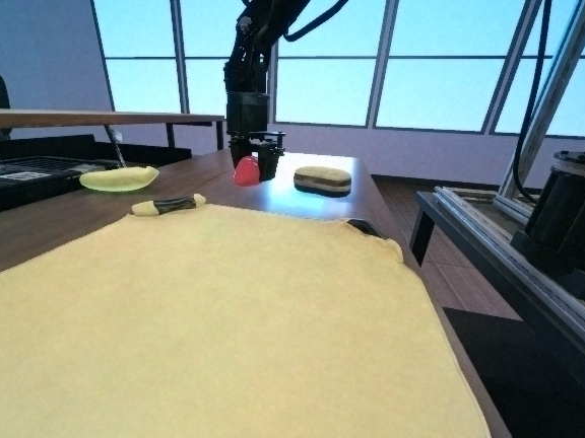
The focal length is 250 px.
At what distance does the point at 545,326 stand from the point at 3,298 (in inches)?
15.32

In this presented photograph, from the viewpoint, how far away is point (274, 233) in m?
0.25

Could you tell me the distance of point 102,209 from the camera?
28.5 centimetres

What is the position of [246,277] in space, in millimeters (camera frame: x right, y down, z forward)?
(-36, 44, 183)

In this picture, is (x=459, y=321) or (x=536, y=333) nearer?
(x=536, y=333)

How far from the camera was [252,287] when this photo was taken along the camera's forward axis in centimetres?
17.3

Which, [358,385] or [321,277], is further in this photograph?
[321,277]

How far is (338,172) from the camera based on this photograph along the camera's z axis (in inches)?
14.85

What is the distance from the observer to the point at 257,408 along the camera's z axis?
0.10 meters

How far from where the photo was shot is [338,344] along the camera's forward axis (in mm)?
136

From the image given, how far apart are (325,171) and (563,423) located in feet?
1.80

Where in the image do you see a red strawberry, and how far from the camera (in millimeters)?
(250, 177), 320 millimeters

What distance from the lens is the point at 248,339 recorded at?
0.13 metres

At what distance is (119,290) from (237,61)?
10.36 inches

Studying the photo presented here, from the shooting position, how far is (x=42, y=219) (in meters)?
0.25

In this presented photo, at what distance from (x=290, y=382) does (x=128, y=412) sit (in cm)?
6.8

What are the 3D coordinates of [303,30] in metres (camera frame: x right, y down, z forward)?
(0.008, -0.177, 0.234)

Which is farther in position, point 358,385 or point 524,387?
point 524,387
